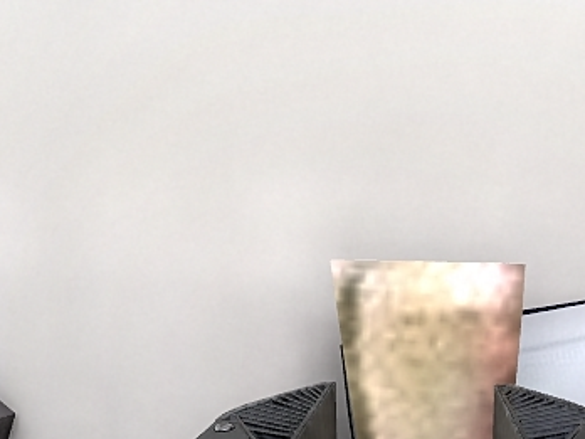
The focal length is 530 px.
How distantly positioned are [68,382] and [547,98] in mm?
235

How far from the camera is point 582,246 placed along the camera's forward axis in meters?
0.18

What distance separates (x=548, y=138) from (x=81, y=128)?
0.20 m

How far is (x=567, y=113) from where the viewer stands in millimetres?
195

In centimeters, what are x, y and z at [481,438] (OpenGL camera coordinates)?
(5.6, -6.7, -14.6)

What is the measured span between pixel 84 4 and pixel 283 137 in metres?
0.13

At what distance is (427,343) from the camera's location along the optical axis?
151 millimetres

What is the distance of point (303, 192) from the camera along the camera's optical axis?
20.8 cm

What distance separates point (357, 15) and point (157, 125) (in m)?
0.10

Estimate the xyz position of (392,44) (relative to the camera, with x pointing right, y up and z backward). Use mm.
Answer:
(38, 73, -213)

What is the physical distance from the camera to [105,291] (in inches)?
8.58

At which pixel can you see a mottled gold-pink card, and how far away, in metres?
[424,355], 0.151 metres

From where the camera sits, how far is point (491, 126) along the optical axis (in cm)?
19.9

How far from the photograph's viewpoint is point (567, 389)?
175 millimetres

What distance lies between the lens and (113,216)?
222 millimetres
